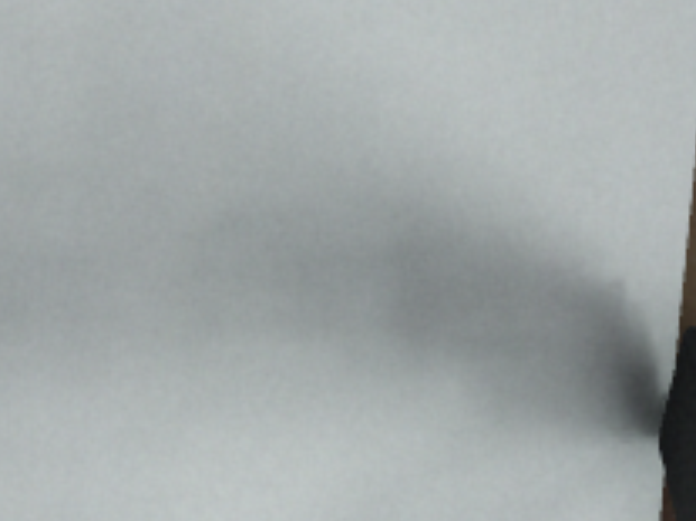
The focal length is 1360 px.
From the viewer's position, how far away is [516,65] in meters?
0.113

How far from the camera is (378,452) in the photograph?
12.1 centimetres

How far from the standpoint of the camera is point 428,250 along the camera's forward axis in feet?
0.382

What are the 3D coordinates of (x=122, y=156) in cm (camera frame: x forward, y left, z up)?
(10.9, 1.8, 0.8)

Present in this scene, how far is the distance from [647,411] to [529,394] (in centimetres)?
1.1

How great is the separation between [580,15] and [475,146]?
13 mm

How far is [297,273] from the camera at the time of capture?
115mm

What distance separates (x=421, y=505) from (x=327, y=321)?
20mm

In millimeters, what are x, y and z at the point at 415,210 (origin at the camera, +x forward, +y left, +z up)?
(115, -6, 4)

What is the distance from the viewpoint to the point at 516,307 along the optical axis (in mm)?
119

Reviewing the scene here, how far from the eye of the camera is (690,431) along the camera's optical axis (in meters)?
0.117

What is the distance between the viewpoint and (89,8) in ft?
0.345

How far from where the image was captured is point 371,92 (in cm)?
11.1

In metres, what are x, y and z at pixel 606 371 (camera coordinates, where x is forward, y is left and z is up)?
(0.123, -0.023, -0.010)

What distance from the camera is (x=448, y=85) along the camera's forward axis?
0.368 ft
